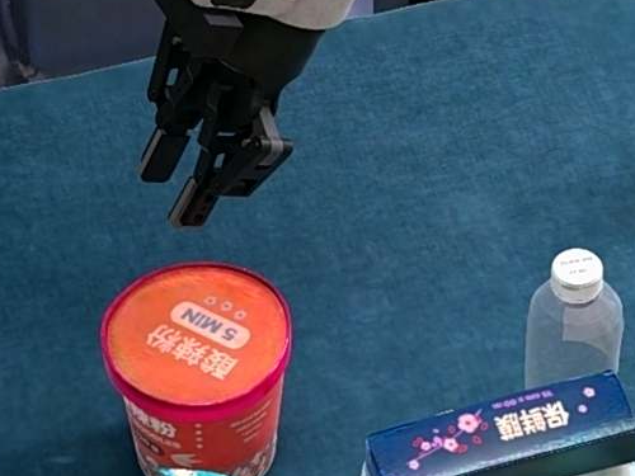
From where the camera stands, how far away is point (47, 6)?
345.4 centimetres

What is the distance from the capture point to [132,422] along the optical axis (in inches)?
119.99

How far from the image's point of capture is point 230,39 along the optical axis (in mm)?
2900

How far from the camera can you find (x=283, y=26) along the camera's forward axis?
2930mm

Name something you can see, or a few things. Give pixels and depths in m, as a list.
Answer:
- dark blue box (459,438): 2.910 m

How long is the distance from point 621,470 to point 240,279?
27.9 cm

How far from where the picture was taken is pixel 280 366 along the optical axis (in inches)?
118.12

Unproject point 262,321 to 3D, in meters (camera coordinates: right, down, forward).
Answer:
(-0.035, 0.053, 3.025)

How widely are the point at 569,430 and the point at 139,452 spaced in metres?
0.314

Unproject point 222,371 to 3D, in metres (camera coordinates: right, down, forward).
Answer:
(-0.059, 0.083, 2.999)

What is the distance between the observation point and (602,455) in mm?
2922

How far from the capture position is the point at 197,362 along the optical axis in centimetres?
300.4

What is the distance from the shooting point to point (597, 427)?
2.913m

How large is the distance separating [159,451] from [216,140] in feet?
0.679
